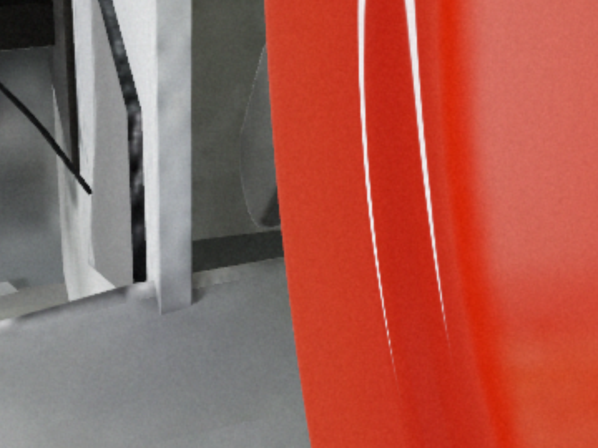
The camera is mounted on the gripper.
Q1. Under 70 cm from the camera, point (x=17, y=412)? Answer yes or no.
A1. No.

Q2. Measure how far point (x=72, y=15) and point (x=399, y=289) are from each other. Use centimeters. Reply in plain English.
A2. Going straight from point (x=72, y=15) to point (x=399, y=289) covers 175.1 cm.

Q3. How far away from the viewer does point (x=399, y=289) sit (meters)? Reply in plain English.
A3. The camera is separated from point (x=399, y=289) by 0.353 m.

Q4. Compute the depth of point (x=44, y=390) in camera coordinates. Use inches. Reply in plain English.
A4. From the lens, point (x=44, y=390) is about 64.0 in away.

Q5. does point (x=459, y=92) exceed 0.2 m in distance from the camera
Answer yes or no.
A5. Yes.

